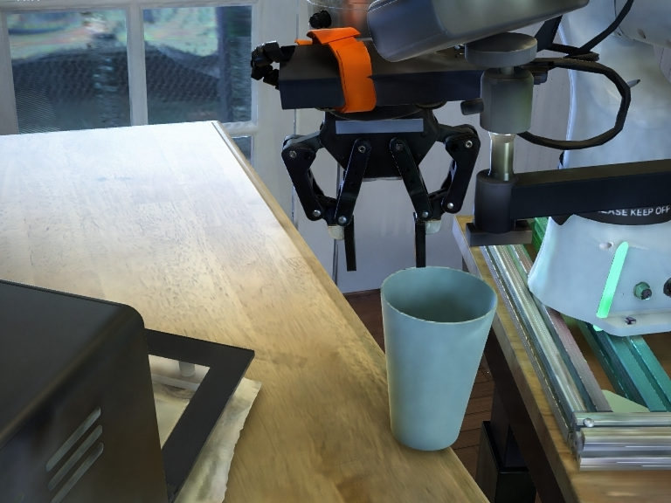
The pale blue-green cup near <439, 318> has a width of 3in.
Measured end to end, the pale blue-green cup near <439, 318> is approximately 6in.
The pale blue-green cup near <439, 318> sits 31in from the camera.
